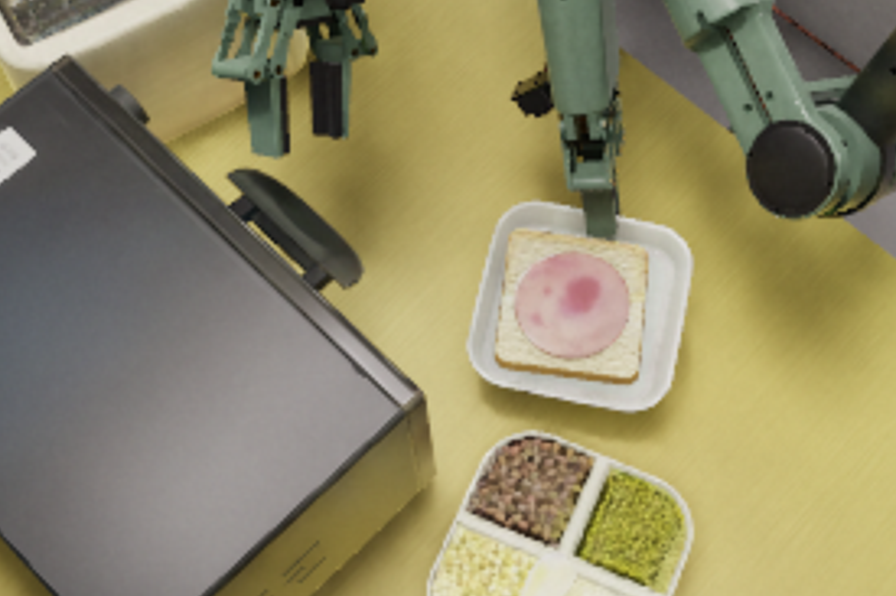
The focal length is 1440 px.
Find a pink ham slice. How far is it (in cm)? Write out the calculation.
Position in the image: (591, 314)
Opposite edges: (531, 264), (612, 344)
Size in pixels = √((612 − 531)² + (344 − 264)²) = 114 px
Physical size ≈ 8.6 cm
Depth = focal length × physical size / size in pixels = 1440 × 8.6 / 114 = 108.6 cm
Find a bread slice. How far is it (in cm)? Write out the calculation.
Position in the image: (620, 372)
Opposite edges: (501, 297), (644, 316)
Size in pixels = √((644 − 501)² + (316 − 297)²) = 144 px
Physical size ≈ 10.7 cm
Depth = focal length × physical size / size in pixels = 1440 × 10.7 / 144 = 107.0 cm
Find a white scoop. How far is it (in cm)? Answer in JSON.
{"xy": [545, 584], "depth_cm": 101.7}
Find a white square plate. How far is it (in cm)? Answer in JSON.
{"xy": [663, 314], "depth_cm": 108.4}
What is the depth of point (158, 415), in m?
0.878
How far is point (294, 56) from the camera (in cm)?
116.7
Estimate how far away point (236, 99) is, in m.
1.161
